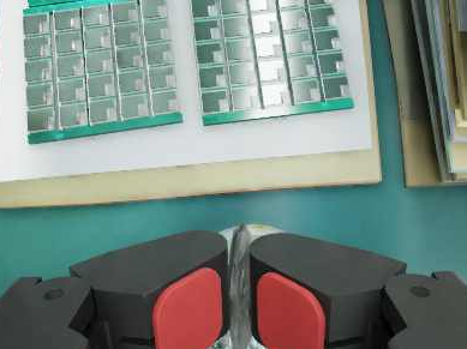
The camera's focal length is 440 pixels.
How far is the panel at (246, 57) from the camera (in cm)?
30.7
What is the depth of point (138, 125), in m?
0.297
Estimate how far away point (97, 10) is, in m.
0.315
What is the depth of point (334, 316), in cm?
14.1
